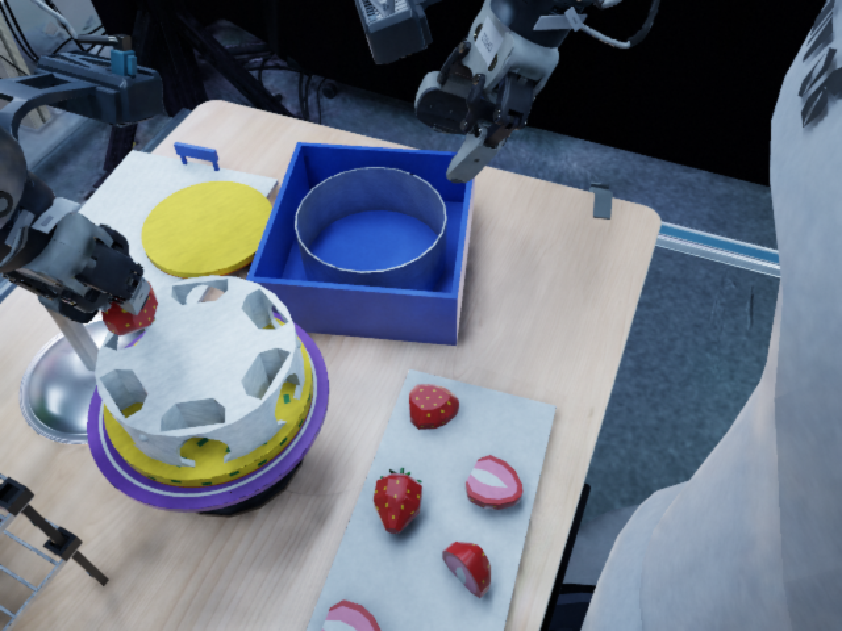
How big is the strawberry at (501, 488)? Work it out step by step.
True size ≈ 4.3 cm
Opposite edges: (471, 473), (520, 498)
Size in the image = √((520 - 471)² + (498 - 473)²) = 55 px
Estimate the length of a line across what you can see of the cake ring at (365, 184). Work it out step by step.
True size ≈ 15.4 cm
Opposite edges: (294, 220), (447, 232)
Size in the image = √((447 - 294)² + (232 - 220)²) = 153 px
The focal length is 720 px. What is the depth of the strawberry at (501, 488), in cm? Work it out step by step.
Distance = focal length × true size / size in the image = 720 × 4.3 / 55 = 56.3 cm
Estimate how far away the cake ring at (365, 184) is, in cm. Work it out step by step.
Distance = focal length × true size / size in the image = 720 × 15.4 / 153 = 72.5 cm
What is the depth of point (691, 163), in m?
1.71
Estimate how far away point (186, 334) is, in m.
0.52
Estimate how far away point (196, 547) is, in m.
0.57
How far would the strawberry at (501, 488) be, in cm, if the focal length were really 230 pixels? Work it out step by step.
Distance = focal length × true size / size in the image = 230 × 4.3 / 55 = 18.0 cm
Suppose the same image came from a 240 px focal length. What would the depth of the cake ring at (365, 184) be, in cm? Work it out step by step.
Distance = focal length × true size / size in the image = 240 × 15.4 / 153 = 24.2 cm
